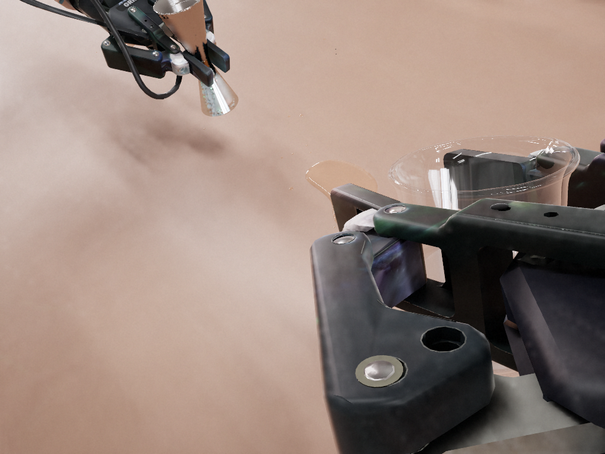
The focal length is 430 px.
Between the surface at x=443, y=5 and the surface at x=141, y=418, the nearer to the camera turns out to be the surface at x=141, y=418.
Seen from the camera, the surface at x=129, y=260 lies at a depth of 0.478 metres.
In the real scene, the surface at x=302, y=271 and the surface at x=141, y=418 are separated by 0.191 metres, point to point.
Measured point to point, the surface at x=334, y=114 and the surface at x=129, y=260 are 0.303 metres apart.
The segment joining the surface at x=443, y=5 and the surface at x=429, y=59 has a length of 0.133 metres.
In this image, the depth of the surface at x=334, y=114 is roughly 0.552 metres.
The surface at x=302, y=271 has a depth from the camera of 0.425 metres.
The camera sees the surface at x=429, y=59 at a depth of 0.579 metres.
